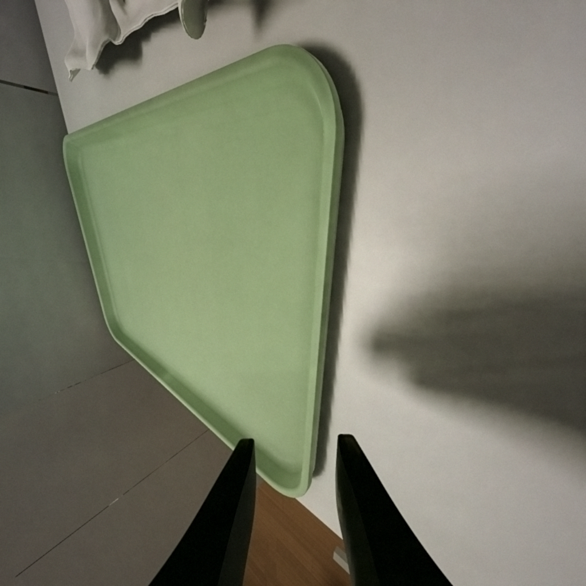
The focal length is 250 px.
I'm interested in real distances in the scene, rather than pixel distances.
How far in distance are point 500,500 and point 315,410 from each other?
85mm

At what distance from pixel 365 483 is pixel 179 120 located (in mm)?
210

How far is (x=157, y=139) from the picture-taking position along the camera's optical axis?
0.190m

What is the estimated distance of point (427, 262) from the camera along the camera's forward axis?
0.325 ft

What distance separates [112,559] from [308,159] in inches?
37.74

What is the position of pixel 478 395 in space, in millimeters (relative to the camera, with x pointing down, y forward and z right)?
(40, 100, 74)

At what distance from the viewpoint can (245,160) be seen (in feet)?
0.461

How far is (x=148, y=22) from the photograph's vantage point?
16.5 centimetres

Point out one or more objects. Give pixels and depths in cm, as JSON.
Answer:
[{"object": "green tray", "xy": [229, 202], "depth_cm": 15.8}]

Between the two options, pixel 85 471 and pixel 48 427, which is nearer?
pixel 48 427

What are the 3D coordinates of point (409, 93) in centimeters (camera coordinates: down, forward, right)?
(-7.0, 8.9, 4.1)

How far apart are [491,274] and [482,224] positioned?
18 mm

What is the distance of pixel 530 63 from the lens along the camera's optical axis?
7.0 centimetres

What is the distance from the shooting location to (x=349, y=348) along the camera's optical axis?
13.3cm

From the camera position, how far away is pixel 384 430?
5.21 inches

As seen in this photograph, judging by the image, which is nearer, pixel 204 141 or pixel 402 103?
pixel 402 103

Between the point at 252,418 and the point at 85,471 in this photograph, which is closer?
the point at 252,418

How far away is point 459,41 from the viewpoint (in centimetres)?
7.7
